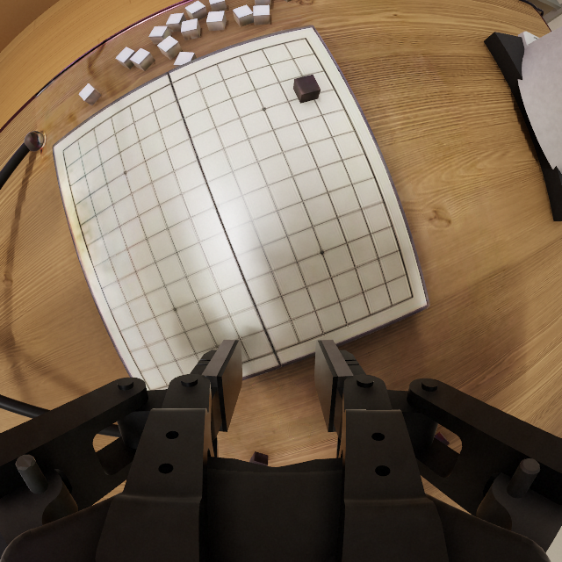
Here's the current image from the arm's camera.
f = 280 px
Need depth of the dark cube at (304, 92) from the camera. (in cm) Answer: The camera is 11.8 cm from the dark cube at (304, 92).
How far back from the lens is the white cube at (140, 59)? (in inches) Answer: The camera is 4.9 in from the white cube at (140, 59).
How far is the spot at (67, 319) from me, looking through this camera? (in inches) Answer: 6.3 in from the camera.
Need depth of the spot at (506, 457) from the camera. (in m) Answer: It's roughly 0.036 m from the lens.
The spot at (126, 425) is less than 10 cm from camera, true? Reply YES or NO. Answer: YES
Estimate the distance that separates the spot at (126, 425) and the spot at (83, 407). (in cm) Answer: About 1.4 cm.
